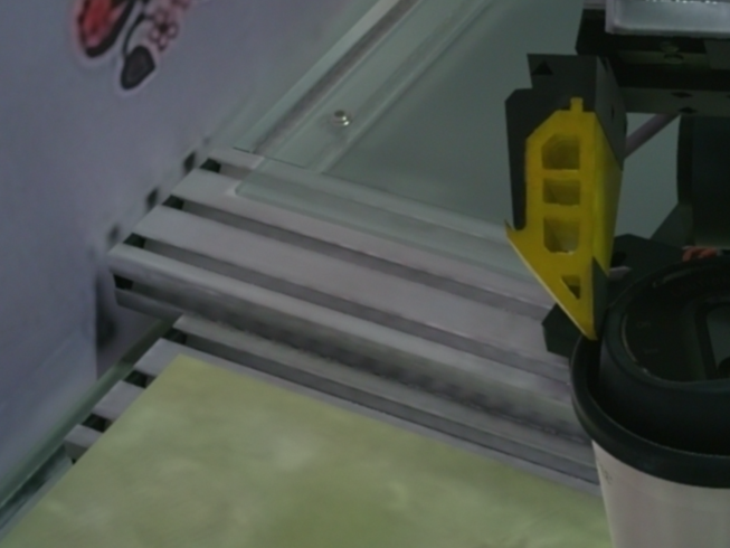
<question>In terms of distance from the camera, does the spot at (367, 404) exceed the black lid at (713, 415)? Yes or no?</question>
<answer>yes</answer>
<question>In terms of distance from the camera, does the spot at (86, 367) exceed the spot at (331, 540)? Yes or no?</question>
<answer>yes</answer>
<question>Range to the spot at (195, 329)?</question>
<answer>107.9 cm</answer>
<question>Please determine how far apart the spot at (200, 324) and the spot at (86, 367) are.</question>
<answer>7.0 cm</answer>
<question>Looking at this photo, what's the depth of the spot at (200, 324)?</question>
<answer>108.1 cm</answer>
